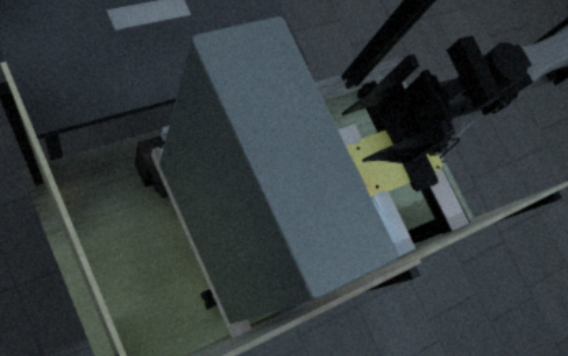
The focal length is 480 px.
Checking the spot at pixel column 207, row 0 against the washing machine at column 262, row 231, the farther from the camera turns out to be the spot at pixel column 207, row 0.
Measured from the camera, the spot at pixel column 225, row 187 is 2.4 ft away.
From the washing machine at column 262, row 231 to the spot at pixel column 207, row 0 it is 3.2 ft.
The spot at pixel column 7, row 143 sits 5.9 ft from the camera.
